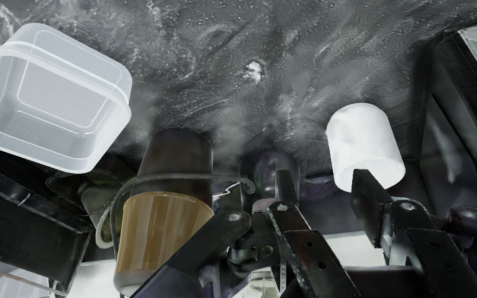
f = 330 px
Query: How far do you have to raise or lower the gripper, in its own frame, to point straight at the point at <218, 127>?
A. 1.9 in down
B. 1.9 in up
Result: A.
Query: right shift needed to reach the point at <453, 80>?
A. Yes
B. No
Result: A.
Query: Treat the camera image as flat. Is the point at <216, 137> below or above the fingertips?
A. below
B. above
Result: B.
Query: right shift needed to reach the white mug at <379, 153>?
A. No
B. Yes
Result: B.
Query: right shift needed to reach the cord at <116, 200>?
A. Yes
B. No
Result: B.
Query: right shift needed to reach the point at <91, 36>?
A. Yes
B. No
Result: B.
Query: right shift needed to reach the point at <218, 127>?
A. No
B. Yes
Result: A.
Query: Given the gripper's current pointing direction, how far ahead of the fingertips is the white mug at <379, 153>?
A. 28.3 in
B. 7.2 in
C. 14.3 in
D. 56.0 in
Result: B.
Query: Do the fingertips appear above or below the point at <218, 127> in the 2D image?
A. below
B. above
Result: A.
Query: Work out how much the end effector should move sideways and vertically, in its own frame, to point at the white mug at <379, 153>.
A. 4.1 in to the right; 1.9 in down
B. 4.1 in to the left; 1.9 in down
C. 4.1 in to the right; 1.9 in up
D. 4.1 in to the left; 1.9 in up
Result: A.
